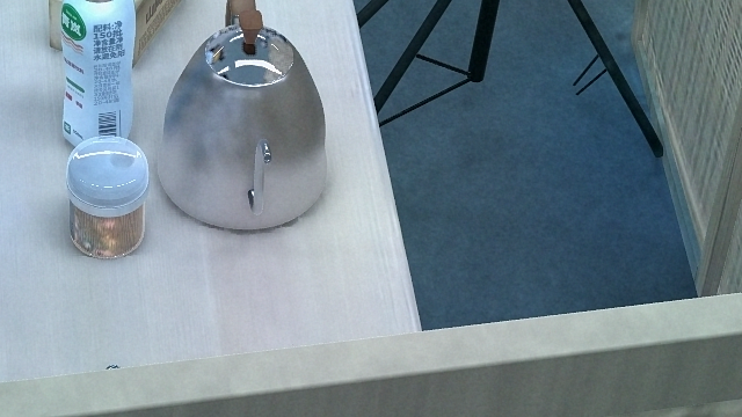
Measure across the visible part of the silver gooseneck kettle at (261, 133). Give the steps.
Physical span ≈ 14.4 cm
Edges: (163, 127), (325, 137)
Apparent span = sqrt((325 - 163)^2 + (137 - 127)^2) = 162 px
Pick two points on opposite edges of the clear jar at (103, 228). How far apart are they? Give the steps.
Physical span ≈ 6.6 cm
Edges: (69, 228), (144, 230)
Apparent span = sqrt((144 - 69)^2 + (230 - 228)^2) = 75 px
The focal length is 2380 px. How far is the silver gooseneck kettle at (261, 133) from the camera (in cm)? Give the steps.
Distance from the camera = focal length * physical span / apparent span = 2380 * 14.4 / 162 = 211.6 cm
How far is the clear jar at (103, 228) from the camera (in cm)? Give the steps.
Distance from the camera = focal length * physical span / apparent span = 2380 * 6.6 / 75 = 209.4 cm
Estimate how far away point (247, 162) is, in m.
2.08
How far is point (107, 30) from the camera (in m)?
2.07
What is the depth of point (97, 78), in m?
2.11
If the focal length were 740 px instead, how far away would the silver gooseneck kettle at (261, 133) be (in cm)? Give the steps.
Distance from the camera = focal length * physical span / apparent span = 740 * 14.4 / 162 = 65.8 cm
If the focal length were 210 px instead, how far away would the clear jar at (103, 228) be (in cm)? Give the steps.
Distance from the camera = focal length * physical span / apparent span = 210 * 6.6 / 75 = 18.5 cm
